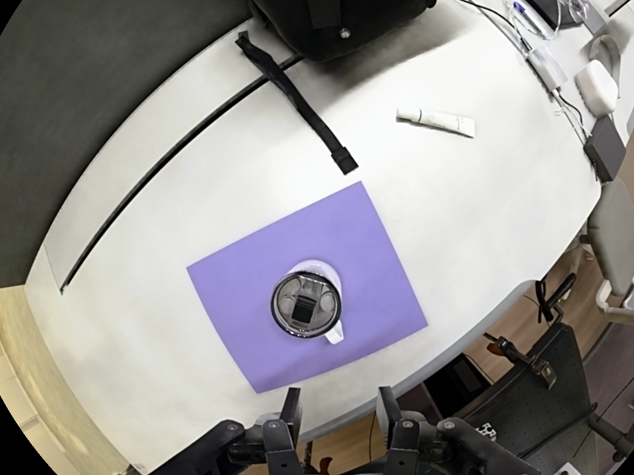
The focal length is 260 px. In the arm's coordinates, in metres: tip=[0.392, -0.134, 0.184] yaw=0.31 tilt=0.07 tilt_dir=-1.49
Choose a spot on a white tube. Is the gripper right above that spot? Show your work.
White tube: at (468, 126)
Going straight down, the gripper lands at: (339, 296)
Gap right in the picture ≈ 0.223 m
Gap up in the picture ≈ 0.277 m
Picture right, in the arm's axes = (cos(yaw), sin(yaw)) = (cos(0.31), sin(0.31)) = (0.952, 0.305)
Picture up, in the arm's axes = (-sin(yaw), cos(yaw)) = (-0.305, 0.952)
Move = gap right × picture right + gap up × picture up = 0.223 × (0.952, 0.305) + 0.277 × (-0.305, 0.952) = (0.128, 0.332) m
Target = tip + move = (0.392, -0.134) + (0.128, 0.332) = (0.520, 0.198) m
Length of the move = √(0.128² + 0.332²) = 0.356 m
Lined up (within 0.02 m)? 0.356 ≥ 0.02, so no
